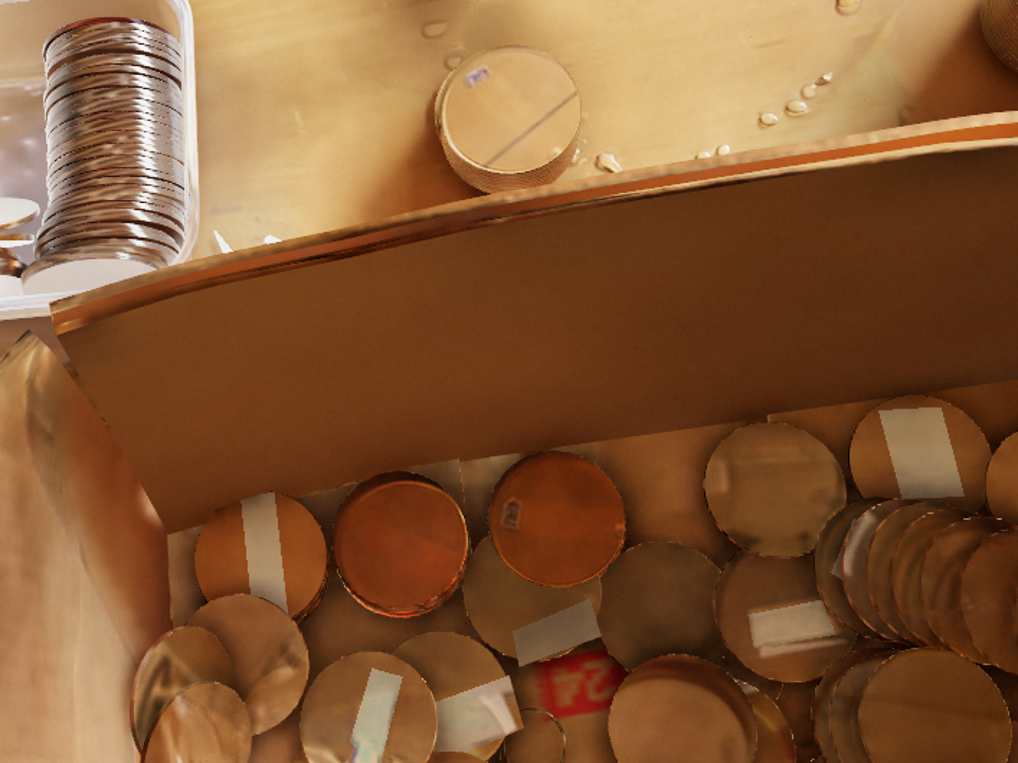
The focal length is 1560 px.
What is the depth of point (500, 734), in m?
0.551
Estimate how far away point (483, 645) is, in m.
0.562
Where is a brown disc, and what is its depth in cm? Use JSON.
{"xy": [465, 678], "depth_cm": 55.9}
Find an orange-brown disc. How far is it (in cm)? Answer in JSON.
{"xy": [547, 527], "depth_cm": 57.1}
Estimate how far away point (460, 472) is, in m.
0.588
